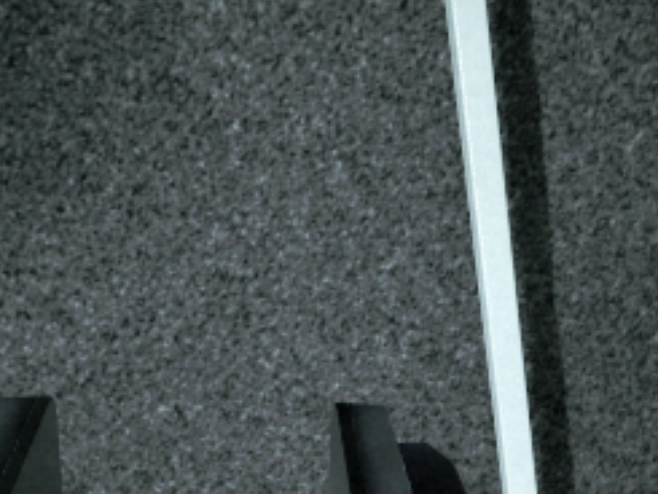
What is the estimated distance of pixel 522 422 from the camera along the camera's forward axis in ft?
2.569

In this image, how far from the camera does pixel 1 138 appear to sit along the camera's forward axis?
32.99 inches

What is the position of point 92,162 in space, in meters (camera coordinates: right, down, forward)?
(-0.219, -0.078, 0.861)

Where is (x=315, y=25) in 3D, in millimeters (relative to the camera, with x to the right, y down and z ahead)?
(-13, -201, 857)

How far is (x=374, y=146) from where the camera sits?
90.7cm

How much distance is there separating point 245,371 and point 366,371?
0.125m

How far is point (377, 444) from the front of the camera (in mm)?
105

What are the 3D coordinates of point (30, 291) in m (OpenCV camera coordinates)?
(-0.287, 0.043, 0.892)

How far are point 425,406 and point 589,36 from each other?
15.99 inches

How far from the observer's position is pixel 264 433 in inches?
39.04

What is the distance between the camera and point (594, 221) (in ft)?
3.205

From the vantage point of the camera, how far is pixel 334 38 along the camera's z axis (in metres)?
0.865

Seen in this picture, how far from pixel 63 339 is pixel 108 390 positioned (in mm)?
72

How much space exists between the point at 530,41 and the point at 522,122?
7.6 centimetres

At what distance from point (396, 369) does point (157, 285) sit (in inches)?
10.38

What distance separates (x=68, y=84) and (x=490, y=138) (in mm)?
381

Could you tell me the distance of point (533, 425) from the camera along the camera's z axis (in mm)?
1047

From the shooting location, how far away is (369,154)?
90.9cm
